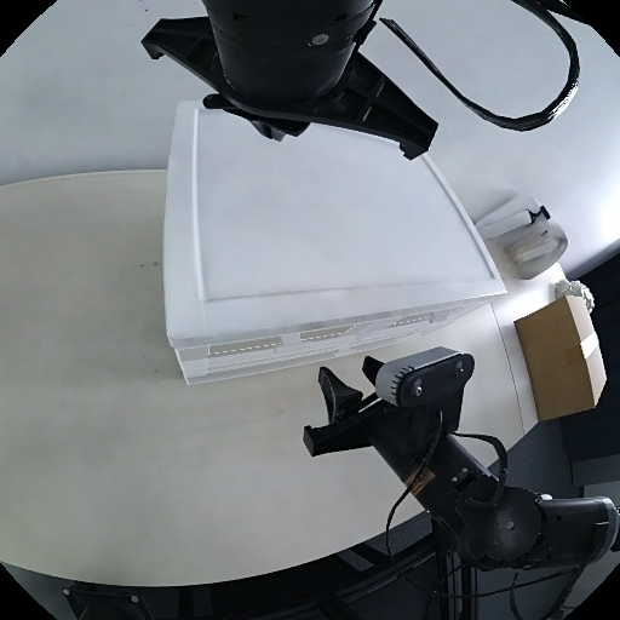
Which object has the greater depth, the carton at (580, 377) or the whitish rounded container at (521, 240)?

the whitish rounded container

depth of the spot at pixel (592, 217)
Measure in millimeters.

roughly 805 mm

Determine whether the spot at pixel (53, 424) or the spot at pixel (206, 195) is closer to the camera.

the spot at pixel (206, 195)

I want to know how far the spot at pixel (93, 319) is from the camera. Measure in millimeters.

roughly 302 mm

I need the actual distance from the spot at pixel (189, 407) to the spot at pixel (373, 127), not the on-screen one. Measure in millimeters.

roughly 348 mm

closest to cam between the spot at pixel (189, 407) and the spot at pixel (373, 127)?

the spot at pixel (373, 127)

